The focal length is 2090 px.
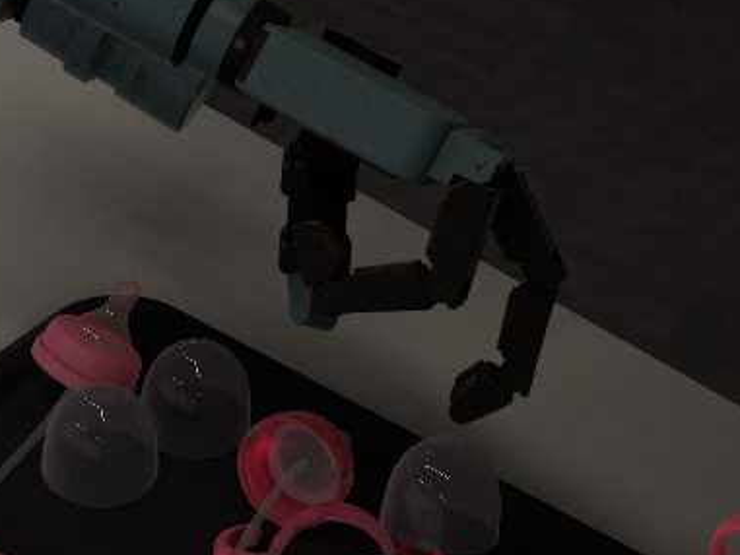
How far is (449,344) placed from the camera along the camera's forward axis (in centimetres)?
120.7

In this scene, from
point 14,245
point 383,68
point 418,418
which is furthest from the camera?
point 14,245

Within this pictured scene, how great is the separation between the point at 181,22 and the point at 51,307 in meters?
0.35

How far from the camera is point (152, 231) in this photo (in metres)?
1.26

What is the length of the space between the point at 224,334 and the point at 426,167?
338 millimetres

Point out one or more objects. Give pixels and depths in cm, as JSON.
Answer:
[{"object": "clear dome cap", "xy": [98, 470], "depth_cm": 105.0}]

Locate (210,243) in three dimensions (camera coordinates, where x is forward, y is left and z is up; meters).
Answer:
(1.258, 0.096, 0.021)

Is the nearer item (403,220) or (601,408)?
(601,408)

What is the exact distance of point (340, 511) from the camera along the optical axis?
1000 mm

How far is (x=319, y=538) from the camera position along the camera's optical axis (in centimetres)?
106.4

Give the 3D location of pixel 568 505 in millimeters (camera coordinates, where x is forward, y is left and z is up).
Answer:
(1110, -105, -121)

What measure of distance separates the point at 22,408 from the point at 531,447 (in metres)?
0.28

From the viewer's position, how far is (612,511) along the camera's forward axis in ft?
3.64

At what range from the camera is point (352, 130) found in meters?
0.84

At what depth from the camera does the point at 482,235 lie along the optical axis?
2.802 feet

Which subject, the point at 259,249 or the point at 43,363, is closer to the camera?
the point at 43,363

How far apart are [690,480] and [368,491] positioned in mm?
179

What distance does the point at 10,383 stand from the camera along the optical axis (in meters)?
1.12
